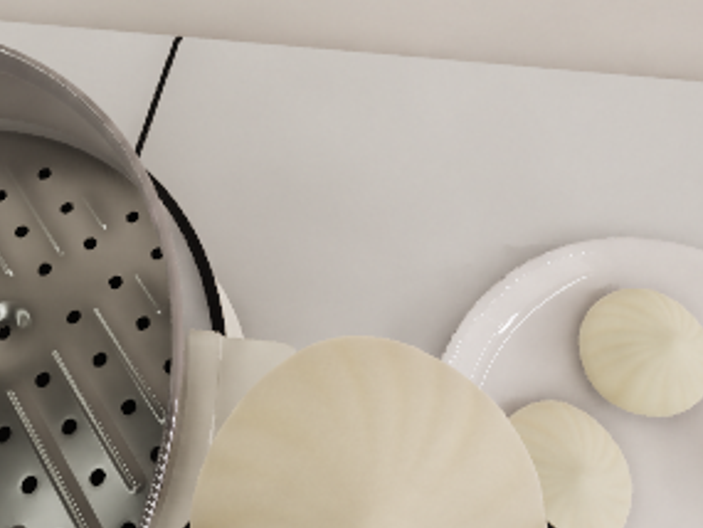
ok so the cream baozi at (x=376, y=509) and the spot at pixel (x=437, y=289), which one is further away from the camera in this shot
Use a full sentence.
In this photo, of the cream baozi at (x=376, y=509) and the spot at pixel (x=437, y=289), the more distant one is the spot at pixel (x=437, y=289).
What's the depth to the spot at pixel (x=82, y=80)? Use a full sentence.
The spot at pixel (x=82, y=80) appears at a camera distance of 0.464 metres.
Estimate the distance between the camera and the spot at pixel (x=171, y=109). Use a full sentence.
From where the picture was taken, the spot at pixel (x=171, y=109) is about 0.456 metres away.
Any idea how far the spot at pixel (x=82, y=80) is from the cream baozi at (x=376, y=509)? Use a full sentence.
The segment joining the spot at pixel (x=82, y=80) and the cream baozi at (x=376, y=509) has a length of 0.481 metres.
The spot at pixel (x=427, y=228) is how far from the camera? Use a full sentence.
The range from the camera to the spot at pixel (x=427, y=228) is 0.428 metres.
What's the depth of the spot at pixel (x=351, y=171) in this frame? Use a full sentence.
From where the picture was taken, the spot at pixel (x=351, y=171) is about 0.441 metres away.
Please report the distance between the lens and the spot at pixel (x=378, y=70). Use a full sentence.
Relative to the camera, the spot at pixel (x=378, y=70) sits at a depth of 0.467 metres.
